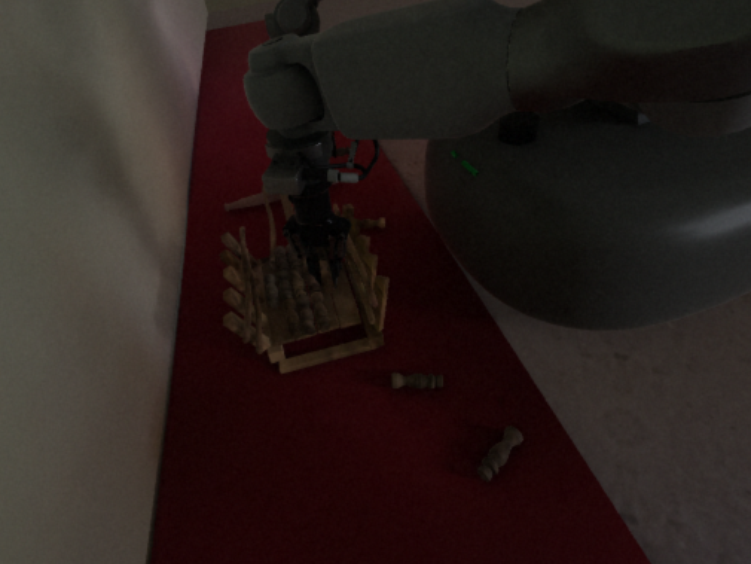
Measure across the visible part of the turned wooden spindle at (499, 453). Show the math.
Actual size ≈ 7.8 cm
Edges: (482, 477), (517, 430)
Size in pixels = √((517 - 482)² + (477 - 430)²) = 59 px
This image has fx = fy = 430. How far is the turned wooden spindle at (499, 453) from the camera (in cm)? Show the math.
Depth = focal length · actual size / size in pixels = 430 · 7.8 / 59 = 56.8 cm
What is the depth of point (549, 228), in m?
0.57
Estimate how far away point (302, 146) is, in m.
0.47
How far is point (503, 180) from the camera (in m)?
0.62
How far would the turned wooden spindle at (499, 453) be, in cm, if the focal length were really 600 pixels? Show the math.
Depth = focal length · actual size / size in pixels = 600 · 7.8 / 59 = 79.3 cm
